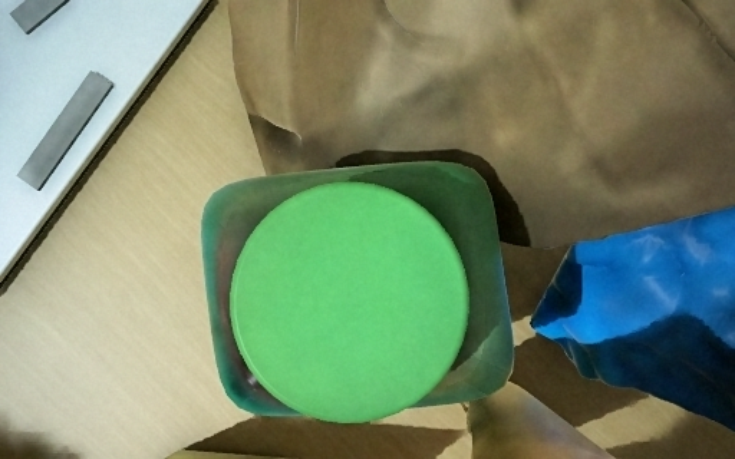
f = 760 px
the surface at (577, 62) z-depth = 21.4 centimetres
the surface at (61, 284) distance from lens = 38.2 centimetres
camera range to the surface at (534, 237) = 23.0 centimetres
distance the surface at (534, 237) to the surface at (626, 426) = 19.1 centimetres
the surface at (626, 426) camera depth = 37.6 centimetres
the surface at (221, 365) depth = 21.5 centimetres
the surface at (125, 420) depth = 37.9 centimetres
the surface at (76, 112) distance to camera = 37.0 centimetres
